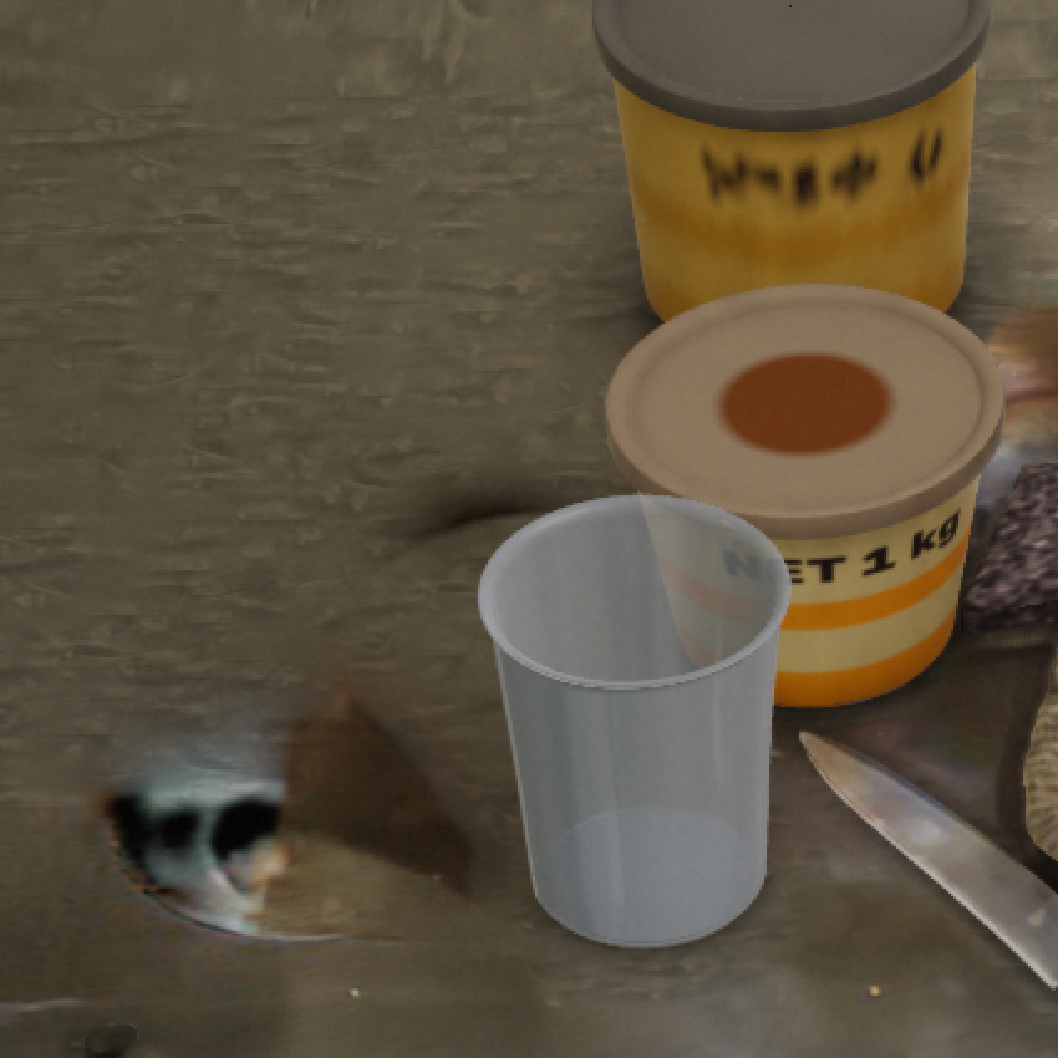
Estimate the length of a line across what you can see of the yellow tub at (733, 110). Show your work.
Actual span ≈ 13.4 cm
Edges: (617, 109), (972, 100)
Span in the image = √((972 - 617)² + (109 - 100)²) = 355 px
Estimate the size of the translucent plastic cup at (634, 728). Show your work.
Actual span ≈ 15.6 cm
Edges: (634, 495), (634, 947)
Span in the image = 947 - 495 = 452 px
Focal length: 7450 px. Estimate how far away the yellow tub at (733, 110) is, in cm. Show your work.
Depth = focal length × actual span / span in the image = 7450 × 13.4 / 355 = 281.2 cm
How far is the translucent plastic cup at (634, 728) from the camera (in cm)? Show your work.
Depth = focal length × actual span / span in the image = 7450 × 15.6 / 452 = 257.1 cm
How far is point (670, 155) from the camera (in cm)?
280.2
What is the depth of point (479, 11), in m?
3.060
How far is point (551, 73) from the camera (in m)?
3.021
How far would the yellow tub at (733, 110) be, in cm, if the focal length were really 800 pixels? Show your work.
Depth = focal length × actual span / span in the image = 800 × 13.4 / 355 = 30.2 cm
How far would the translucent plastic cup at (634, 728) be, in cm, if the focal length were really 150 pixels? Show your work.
Depth = focal length × actual span / span in the image = 150 × 15.6 / 452 = 5.2 cm
